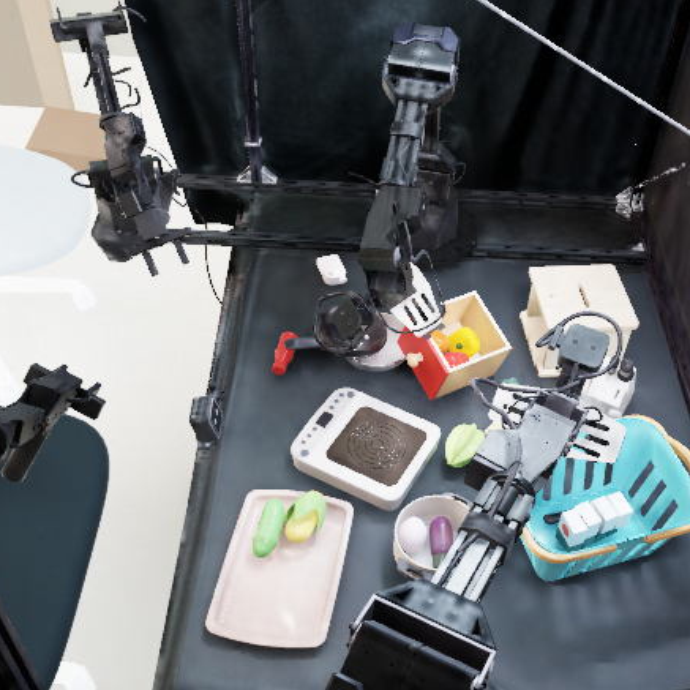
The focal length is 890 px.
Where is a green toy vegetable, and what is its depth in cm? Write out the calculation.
Pixel: (267, 523)
Edges: (259, 557), (279, 500)
Apparent size = sqrt((279 - 259)**2 + (557 - 500)**2) = 60 px
True size ~ 8.1 cm
Distance = focal length * true size / apparent size = 890 * 8.1 / 60 = 120.2 cm
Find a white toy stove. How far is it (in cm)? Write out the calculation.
Pixel: (367, 428)
Edges: (309, 420), (419, 472)
Apparent size = sqrt((419 - 309)**2 + (472 - 420)**2) = 122 px
True size ~ 18.0 cm
Distance = focal length * true size / apparent size = 890 * 18.0 / 122 = 131.3 cm
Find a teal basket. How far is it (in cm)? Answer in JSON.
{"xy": [542, 555], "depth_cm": 106.9}
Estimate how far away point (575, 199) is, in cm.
177.1
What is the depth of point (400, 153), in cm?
119.4
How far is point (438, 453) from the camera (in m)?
1.317
